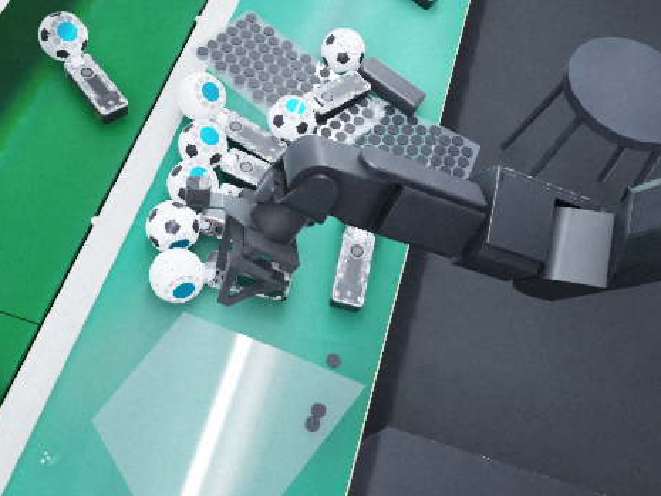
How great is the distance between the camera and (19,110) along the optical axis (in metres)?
1.10

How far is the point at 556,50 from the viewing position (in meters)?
2.49

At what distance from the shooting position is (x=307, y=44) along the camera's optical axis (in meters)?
1.26

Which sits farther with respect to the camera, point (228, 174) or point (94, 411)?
point (228, 174)

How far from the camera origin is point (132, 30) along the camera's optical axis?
1.21m

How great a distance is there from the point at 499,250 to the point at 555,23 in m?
1.88

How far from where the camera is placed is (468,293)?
1.99m

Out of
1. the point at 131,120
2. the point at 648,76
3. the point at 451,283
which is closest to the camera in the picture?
the point at 131,120

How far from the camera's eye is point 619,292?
2079mm

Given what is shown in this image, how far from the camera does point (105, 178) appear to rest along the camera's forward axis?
3.522 ft

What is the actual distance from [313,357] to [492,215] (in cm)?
28.6

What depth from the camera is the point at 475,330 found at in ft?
6.38

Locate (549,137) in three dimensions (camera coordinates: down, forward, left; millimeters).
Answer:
(-310, 2302, -612)

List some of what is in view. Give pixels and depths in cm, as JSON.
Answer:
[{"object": "clear plastic sheet", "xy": [206, 435], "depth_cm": 92.4}, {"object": "soccer ball fan", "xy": [348, 56], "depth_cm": 119.7}]

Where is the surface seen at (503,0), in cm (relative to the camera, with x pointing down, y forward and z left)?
(-77.1, 255.8, -54.0)

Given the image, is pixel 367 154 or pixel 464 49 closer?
pixel 367 154

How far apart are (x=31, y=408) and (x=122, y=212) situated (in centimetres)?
27.6

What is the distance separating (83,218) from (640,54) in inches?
53.37
